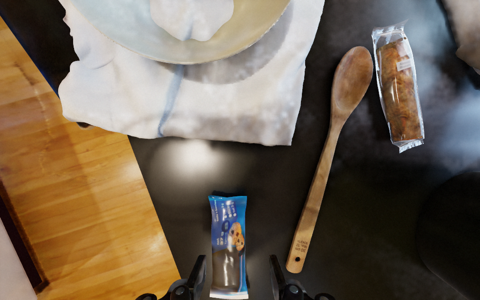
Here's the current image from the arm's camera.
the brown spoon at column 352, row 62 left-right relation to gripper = right
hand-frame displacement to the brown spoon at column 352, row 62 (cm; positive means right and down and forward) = (14.4, -22.3, 1.7)
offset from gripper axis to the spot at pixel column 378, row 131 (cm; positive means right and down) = (19.2, -14.0)
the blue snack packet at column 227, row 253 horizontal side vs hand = left
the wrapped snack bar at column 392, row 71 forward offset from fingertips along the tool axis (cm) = 0.9
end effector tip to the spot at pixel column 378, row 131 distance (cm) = 24.0
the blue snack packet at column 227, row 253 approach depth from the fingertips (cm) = 3.5
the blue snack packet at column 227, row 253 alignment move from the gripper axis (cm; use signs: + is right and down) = (-1.4, 1.4)
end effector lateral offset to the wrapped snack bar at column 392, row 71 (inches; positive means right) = 7.2
